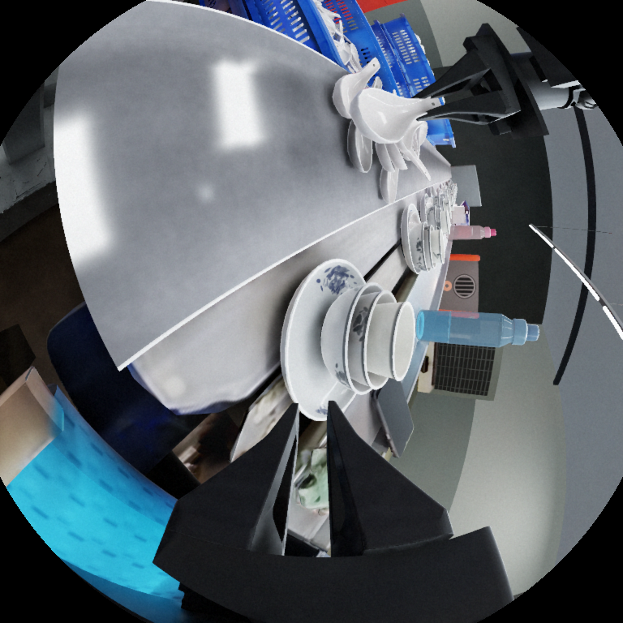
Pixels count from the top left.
Operator: For my depth test, please say which of the spoon near column 388, row 122 and the translucent blue water bottle near column 439, row 330 is the farther object.
A. the spoon
B. the translucent blue water bottle
Robot: B. the translucent blue water bottle
Operator: From this vantage point, how far off is the black phone near column 401, row 430?
A. 340mm
B. 183mm
Robot: A. 340mm
Operator: Measure how far the spot at column 290, row 47 and the blue crate near column 414, row 73 are from each other.
A. 214mm
B. 432mm
C. 872mm
D. 1759mm
Robot: C. 872mm
Operator: In this picture, how far from the camera is the blue crate near column 414, row 73?
A. 515mm
B. 266mm
C. 137mm
D. 71mm
Robot: A. 515mm
Operator: From where this photo was taken, how far away is the spot at column 100, row 479?
A. 70mm
B. 50mm
Robot: A. 70mm
Operator: In the actual world, the black phone near column 401, row 430 is how far from the translucent blue water bottle near column 439, row 330?
A. 219mm
B. 433mm
Robot: A. 219mm
